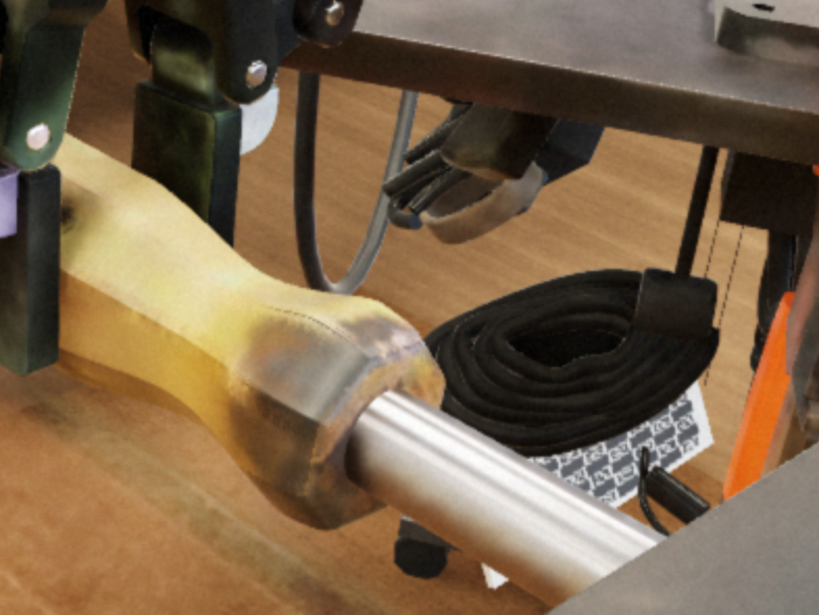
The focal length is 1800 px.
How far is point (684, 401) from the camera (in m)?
1.195
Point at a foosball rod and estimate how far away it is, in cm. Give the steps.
Position in the image: (309, 407)
Edges: (262, 494), (384, 306)
Apparent size = sqrt((384 - 262)^2 + (494 - 306)^2) = 224 px
Real size ≈ 3.4 cm
Distance = focal length * real size / apparent size = 1800 * 3.4 / 224 = 27.3 cm
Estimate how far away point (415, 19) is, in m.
0.550
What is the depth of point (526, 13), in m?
0.565
